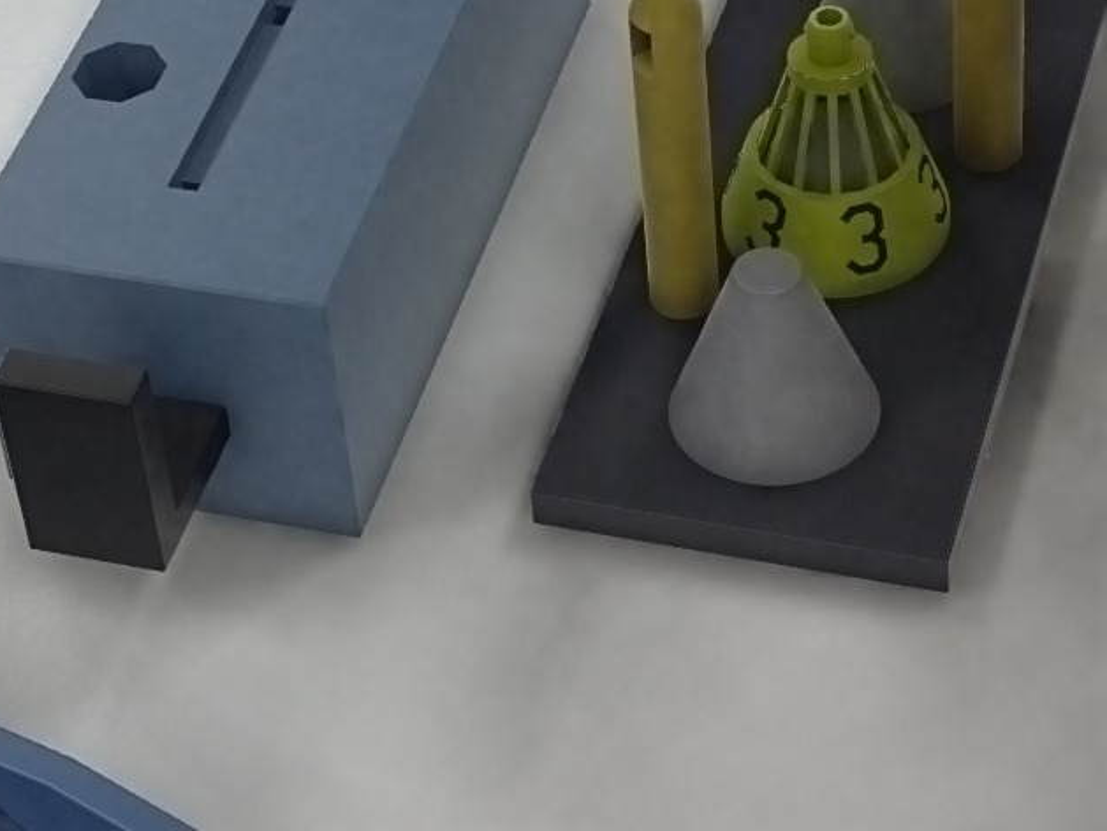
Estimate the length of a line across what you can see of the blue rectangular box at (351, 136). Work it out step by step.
Physical size ≈ 14.1 cm
Edge pixels: (88, 23), (505, 203)
Apparent size = √((505 − 88)² + (203 − 23)²) = 454 px
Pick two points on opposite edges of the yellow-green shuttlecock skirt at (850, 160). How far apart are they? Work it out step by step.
Physical size ≈ 6.1 cm
Edge pixels: (755, 119), (950, 203)
Apparent size = √((950 − 755)² + (203 − 119)²) = 212 px
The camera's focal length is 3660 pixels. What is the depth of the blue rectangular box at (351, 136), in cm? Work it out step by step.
Depth = focal length × physical size ÷ apparent size = 3660 × 14.1 ÷ 454 = 113.7 cm
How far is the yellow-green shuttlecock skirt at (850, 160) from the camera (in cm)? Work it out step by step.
Depth = focal length × physical size ÷ apparent size = 3660 × 6.1 ÷ 212 = 105.3 cm
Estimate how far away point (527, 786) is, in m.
0.949
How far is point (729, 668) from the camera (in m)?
0.970
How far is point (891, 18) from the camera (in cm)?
109.8
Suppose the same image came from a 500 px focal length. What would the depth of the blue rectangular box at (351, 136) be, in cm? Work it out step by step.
Depth = focal length × physical size ÷ apparent size = 500 × 14.1 ÷ 454 = 15.5 cm
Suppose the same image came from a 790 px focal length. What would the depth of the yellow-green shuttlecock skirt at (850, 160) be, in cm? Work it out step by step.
Depth = focal length × physical size ÷ apparent size = 790 × 6.1 ÷ 212 = 22.7 cm
